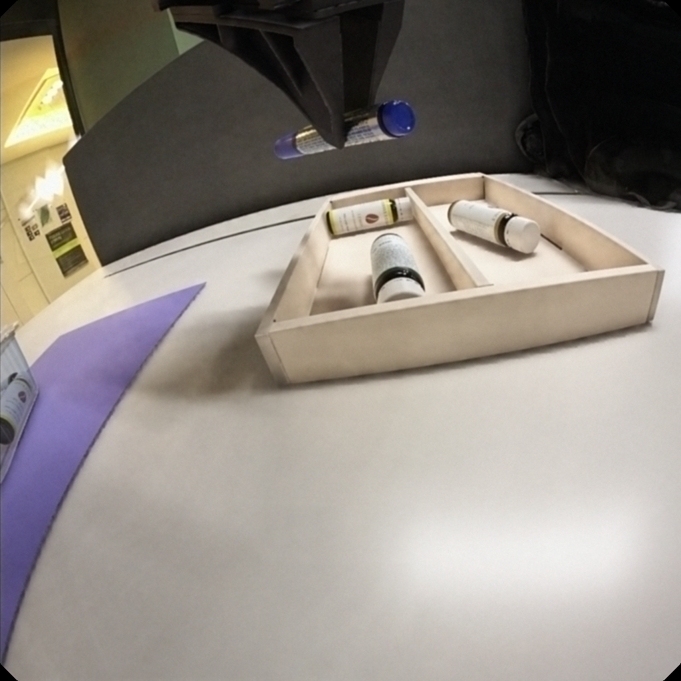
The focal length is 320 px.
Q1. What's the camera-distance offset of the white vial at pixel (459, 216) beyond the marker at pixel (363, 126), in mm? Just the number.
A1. 87

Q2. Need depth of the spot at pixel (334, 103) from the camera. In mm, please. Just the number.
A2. 118

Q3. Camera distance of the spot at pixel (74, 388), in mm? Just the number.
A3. 183

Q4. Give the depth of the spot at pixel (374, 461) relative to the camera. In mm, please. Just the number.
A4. 94

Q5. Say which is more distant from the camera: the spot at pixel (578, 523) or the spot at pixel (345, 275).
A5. spot at pixel (345, 275)

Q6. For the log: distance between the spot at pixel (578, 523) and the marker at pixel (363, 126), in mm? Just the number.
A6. 171

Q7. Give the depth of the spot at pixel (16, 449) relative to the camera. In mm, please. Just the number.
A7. 135

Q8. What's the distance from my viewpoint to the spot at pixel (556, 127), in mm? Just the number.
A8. 310

